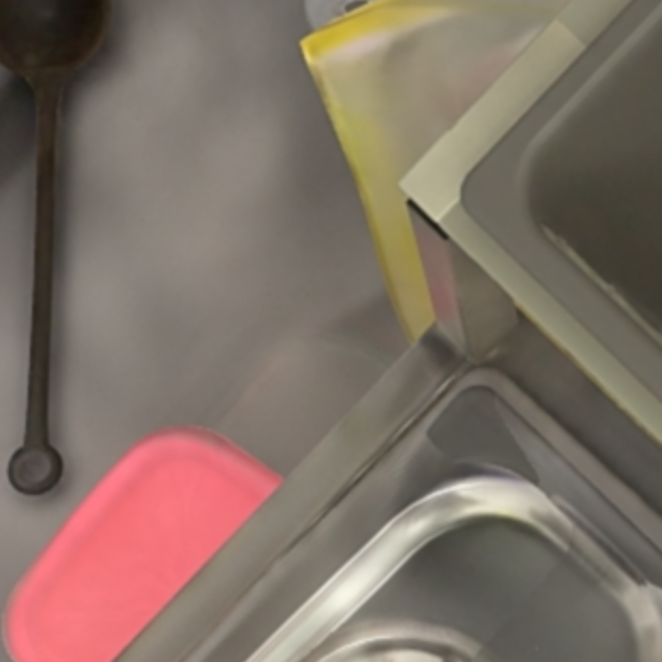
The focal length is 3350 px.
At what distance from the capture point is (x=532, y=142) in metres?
0.755

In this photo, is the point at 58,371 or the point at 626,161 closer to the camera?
the point at 626,161

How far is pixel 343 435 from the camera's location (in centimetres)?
83.5

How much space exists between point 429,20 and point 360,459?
0.424ft

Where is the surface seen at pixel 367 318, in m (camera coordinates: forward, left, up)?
(1.145, -0.012, 0.004)

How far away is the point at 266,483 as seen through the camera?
3.380 feet

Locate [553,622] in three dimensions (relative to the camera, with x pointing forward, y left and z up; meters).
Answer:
(0.803, -0.053, -0.070)

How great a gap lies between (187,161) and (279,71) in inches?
1.85

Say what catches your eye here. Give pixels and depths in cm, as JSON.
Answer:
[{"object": "steel food pan", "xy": [470, 418], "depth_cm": 81.9}]

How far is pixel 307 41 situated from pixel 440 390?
0.109 m

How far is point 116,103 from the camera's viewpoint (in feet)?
3.932

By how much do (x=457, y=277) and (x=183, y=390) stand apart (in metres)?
0.367

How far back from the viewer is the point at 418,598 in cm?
81.6

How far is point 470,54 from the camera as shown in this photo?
90.0 centimetres

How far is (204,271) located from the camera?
1163 mm

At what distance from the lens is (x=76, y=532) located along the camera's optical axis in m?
1.034
